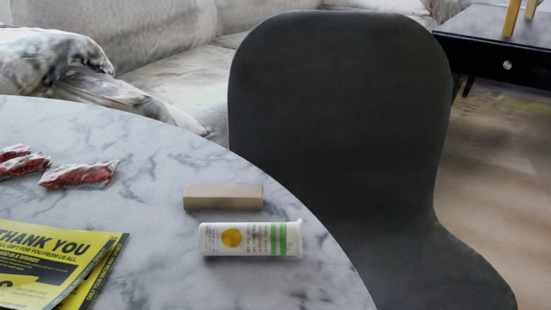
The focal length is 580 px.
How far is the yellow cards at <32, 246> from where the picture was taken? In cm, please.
49.8 cm.
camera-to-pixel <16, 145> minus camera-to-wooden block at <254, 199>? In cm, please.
11.0 cm.
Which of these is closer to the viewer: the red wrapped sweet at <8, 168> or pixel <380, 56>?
The red wrapped sweet at <8, 168>.
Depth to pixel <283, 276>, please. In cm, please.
47.0 cm.
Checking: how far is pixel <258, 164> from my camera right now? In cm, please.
112.5 cm.
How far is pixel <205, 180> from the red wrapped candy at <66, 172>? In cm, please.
14.5 cm.
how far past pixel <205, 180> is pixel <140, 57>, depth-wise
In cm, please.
142.7 cm.
